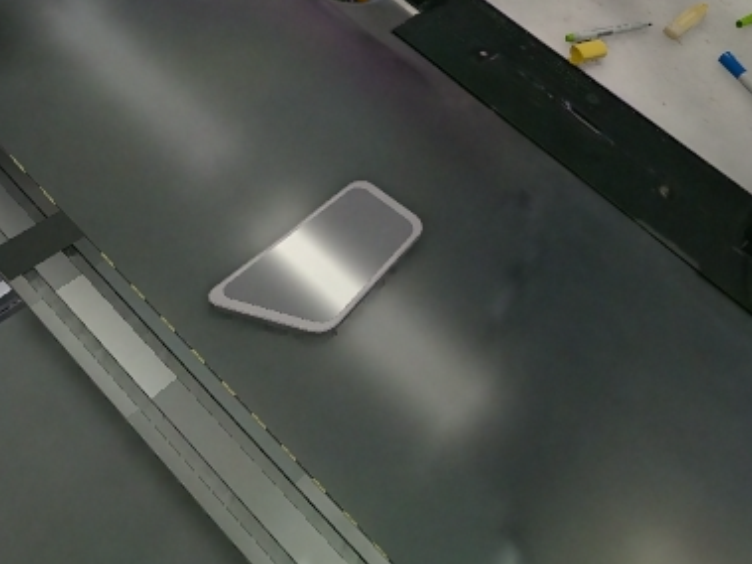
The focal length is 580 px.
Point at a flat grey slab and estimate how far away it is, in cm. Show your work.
Pixel: (366, 235)
Endpoints: (258, 321), (406, 208)
Size in the image = √((406 - 258)² + (321 - 208)²) = 186 px
Actual size ≈ 15.7 cm
Depth = focal length · actual size / size in the image = 580 · 15.7 / 186 = 49.0 cm
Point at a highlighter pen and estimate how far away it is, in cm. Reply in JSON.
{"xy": [697, 10], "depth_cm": 75.4}
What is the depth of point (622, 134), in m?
0.62
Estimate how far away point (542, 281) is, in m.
0.51
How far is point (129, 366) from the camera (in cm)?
40.4
